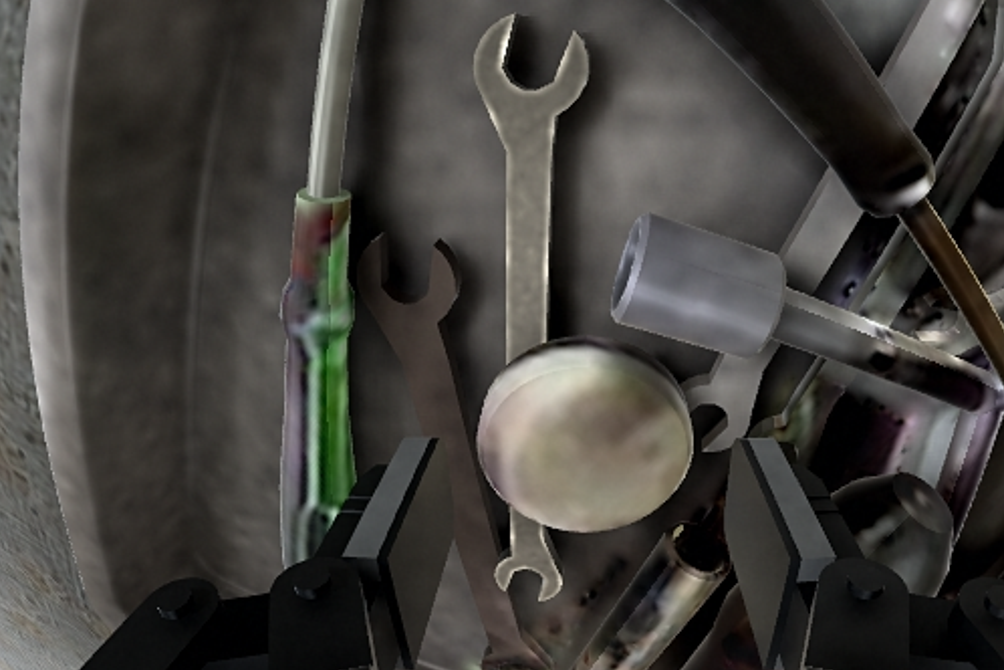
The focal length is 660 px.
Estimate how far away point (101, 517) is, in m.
0.137
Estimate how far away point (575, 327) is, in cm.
12.4
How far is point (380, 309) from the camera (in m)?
0.120
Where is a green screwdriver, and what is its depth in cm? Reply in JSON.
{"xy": [309, 331], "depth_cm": 11.2}
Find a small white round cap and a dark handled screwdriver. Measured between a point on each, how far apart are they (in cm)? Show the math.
Small white round cap: at (593, 422), depth: about 11.5 cm
Dark handled screwdriver: at (781, 39), depth: about 7.1 cm
Difference in the image plane: about 5.4 cm
Depth difference = 11.5 - 7.1 = 4.4 cm
Distance = sqrt(difference in the image plane^2 + depth difference^2) = sqrt(5.4^2 + 4.4^2) = 7.0 cm
